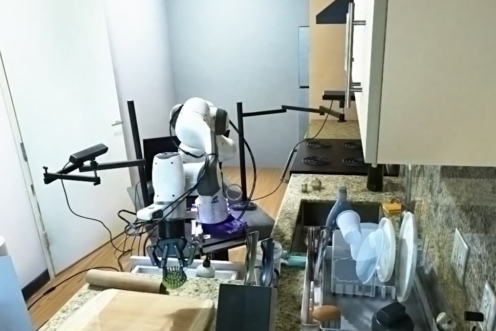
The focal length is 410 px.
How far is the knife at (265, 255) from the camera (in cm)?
98.2
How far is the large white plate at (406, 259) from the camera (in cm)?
118.9
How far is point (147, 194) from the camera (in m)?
2.029
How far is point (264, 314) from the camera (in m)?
0.975
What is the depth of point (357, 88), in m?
0.871
